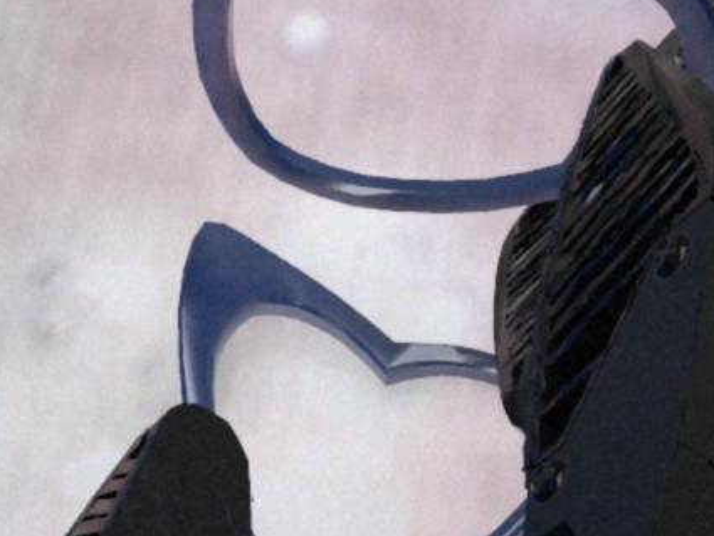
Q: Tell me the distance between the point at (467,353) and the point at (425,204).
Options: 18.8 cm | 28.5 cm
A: 18.8 cm
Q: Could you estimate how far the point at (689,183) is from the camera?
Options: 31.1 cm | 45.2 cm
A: 45.2 cm
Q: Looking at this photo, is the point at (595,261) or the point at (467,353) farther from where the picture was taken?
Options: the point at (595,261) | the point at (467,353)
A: the point at (467,353)
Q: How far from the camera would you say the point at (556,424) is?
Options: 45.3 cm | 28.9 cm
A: 45.3 cm
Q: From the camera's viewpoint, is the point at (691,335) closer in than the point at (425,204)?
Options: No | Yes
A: Yes
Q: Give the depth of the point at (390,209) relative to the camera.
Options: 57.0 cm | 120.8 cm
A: 57.0 cm
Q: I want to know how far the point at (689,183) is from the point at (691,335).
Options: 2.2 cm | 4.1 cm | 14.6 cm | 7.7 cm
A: 2.2 cm
